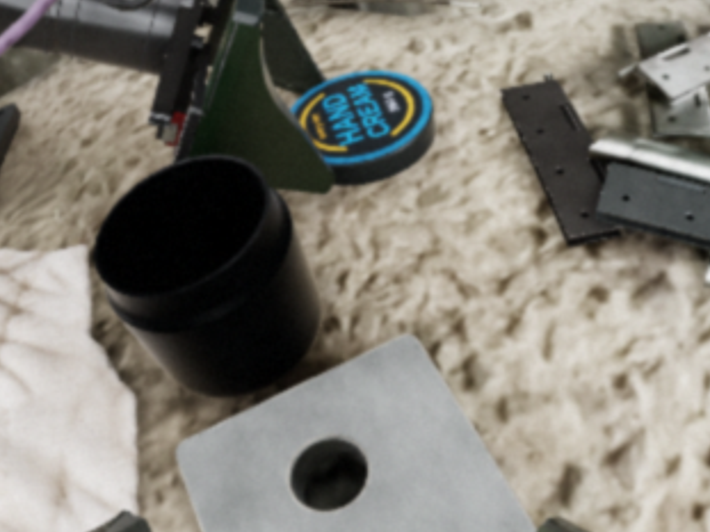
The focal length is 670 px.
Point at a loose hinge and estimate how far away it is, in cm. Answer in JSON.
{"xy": [654, 158], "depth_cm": 30.1}
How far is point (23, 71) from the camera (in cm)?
54.4
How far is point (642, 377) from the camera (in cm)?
25.4
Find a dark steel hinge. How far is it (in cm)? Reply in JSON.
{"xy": [571, 179], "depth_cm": 31.2}
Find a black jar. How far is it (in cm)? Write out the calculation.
Pixel: (186, 250)
Endpoints: (163, 167), (253, 392)
Span in pixels = sqrt((253 - 163)**2 + (392 - 167)**2) = 242 px
True span ~ 10.5 cm
Distance from the camera = focal length * true span / span in pixels = 670 * 10.5 / 242 = 29.1 cm
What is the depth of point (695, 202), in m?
0.277
